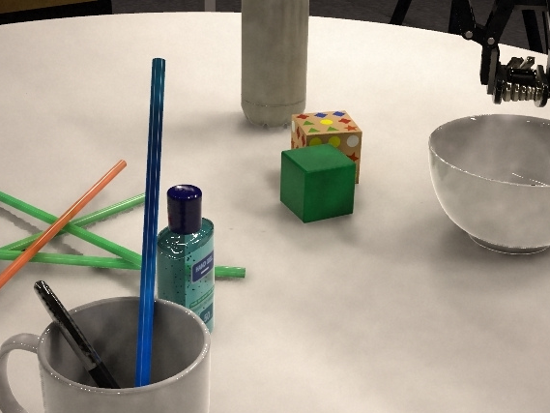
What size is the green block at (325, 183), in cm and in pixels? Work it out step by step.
True span ≈ 6.8 cm
Edges: (280, 183), (354, 183)
Apparent span = 354 - 280 = 74 px
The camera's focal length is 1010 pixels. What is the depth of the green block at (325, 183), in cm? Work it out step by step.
Distance from the camera = focal length × true span / apparent span = 1010 × 6.8 / 74 = 92.8 cm
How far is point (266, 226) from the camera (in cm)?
87.1
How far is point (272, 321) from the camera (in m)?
0.739
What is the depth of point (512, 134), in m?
0.908
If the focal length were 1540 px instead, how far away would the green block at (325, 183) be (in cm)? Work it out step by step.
Distance from the camera = focal length × true span / apparent span = 1540 × 6.8 / 74 = 141.5 cm
